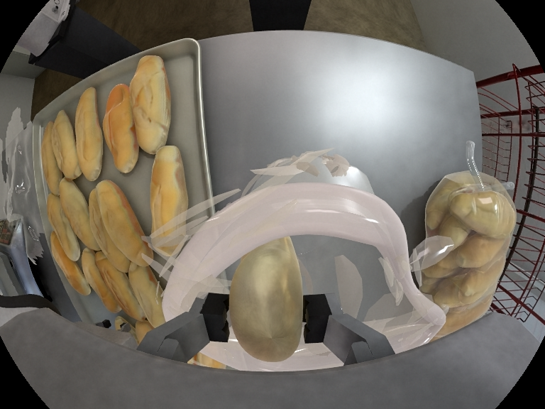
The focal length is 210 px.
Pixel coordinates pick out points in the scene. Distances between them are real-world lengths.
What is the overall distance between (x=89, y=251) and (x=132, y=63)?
343 mm

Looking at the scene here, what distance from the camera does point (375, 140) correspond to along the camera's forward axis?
0.26 meters

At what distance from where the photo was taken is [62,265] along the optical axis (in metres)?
0.28

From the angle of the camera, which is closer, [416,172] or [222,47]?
[222,47]

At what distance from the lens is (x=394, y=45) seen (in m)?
0.23

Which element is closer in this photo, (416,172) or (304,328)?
(304,328)

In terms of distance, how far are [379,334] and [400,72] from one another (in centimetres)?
35.1

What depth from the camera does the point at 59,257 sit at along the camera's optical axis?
0.28 metres

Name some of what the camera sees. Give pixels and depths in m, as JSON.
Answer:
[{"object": "clear plastic bag", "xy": [300, 197], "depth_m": 0.080}, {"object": "red wire rack", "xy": [490, 115], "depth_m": 0.445}]

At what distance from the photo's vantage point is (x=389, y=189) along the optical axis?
28.1cm

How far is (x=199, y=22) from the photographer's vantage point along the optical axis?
939mm

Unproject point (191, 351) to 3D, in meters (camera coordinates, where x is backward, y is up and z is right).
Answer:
(-0.066, -0.060, -0.033)

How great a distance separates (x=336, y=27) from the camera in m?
0.96

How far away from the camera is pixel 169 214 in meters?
0.23

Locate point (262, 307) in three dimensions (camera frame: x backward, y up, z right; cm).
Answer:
(-6.6, -3.5, -0.4)

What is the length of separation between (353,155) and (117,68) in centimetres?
39.1

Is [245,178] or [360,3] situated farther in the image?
[360,3]
